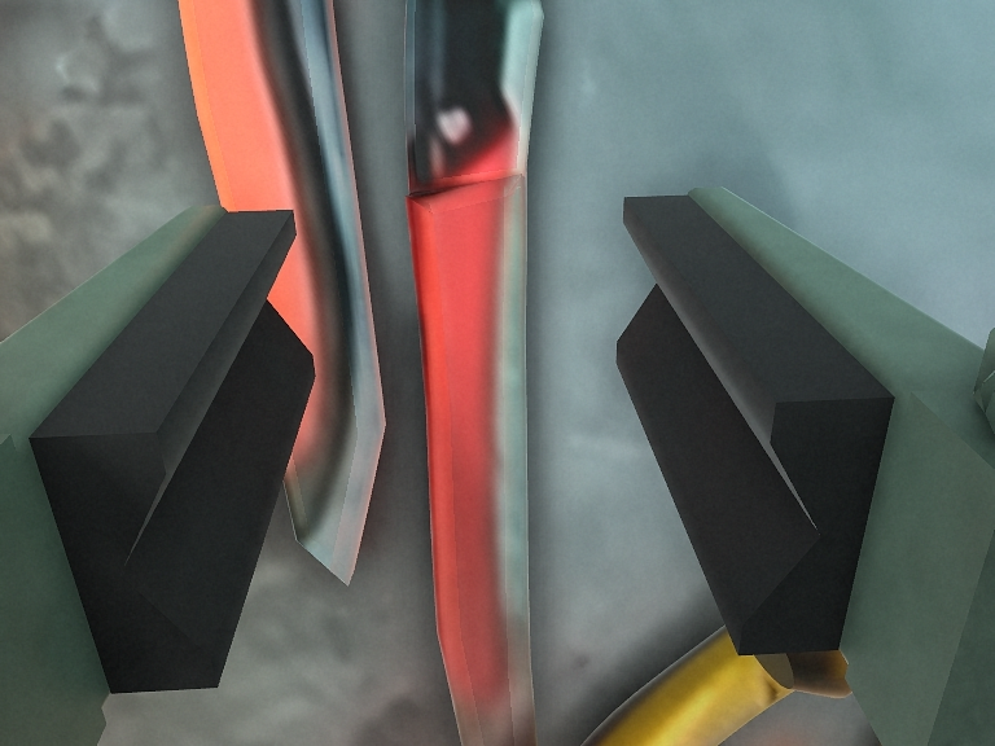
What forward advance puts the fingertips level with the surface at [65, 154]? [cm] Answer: Along the tool axis, the surface at [65, 154] sits beyond the tool tip by 3.4 cm.
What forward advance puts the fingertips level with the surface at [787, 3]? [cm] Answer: The gripper's remaining advance to be level with the surface at [787, 3] is 4.0 cm.
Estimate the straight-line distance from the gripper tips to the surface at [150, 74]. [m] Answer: The distance separating the surface at [150, 74] from the fingertips is 0.062 m.
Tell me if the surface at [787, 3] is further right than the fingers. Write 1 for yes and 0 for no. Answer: 1
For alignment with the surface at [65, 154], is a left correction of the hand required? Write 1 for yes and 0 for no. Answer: 1
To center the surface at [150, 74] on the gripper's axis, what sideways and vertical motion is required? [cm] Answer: The sideways and vertical offset from the gripper's axis to the surface at [150, 74] is 4.5 cm left and 2.0 cm up.
